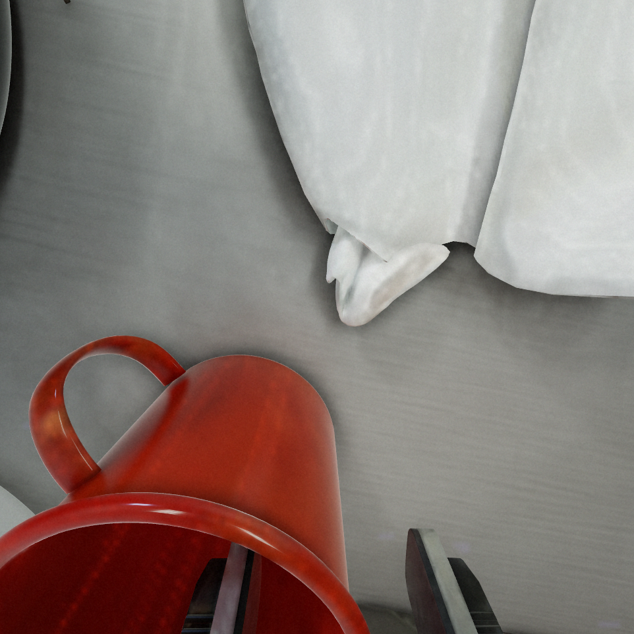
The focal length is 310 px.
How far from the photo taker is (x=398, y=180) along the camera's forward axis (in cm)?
9.7

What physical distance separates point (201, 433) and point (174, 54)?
5.07 inches

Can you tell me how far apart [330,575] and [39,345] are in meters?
0.149

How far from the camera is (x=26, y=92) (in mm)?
107

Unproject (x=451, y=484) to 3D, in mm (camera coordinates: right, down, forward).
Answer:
(63, 76, 159)

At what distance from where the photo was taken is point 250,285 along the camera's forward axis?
0.425ft

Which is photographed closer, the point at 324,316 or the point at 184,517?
the point at 184,517

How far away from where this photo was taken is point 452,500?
162mm

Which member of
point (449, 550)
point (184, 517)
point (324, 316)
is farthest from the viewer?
point (449, 550)

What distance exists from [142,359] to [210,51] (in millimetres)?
117

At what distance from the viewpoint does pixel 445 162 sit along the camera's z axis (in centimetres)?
9.8

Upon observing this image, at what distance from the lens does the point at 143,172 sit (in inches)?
4.55

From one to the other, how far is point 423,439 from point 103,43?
0.205 meters

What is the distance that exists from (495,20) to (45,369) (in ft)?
0.700

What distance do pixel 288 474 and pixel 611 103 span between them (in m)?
0.134

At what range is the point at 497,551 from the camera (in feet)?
0.561

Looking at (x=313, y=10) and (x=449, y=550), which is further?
(x=449, y=550)

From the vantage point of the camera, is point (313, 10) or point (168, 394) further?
point (168, 394)

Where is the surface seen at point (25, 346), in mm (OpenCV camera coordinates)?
(-129, 11, 138)

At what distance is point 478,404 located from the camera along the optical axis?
0.146m

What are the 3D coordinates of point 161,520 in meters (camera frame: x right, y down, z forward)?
(-0.028, 0.035, 0.060)

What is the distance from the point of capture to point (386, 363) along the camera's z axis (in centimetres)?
14.0

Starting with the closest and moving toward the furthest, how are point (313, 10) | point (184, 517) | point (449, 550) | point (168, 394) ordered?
point (184, 517)
point (313, 10)
point (168, 394)
point (449, 550)
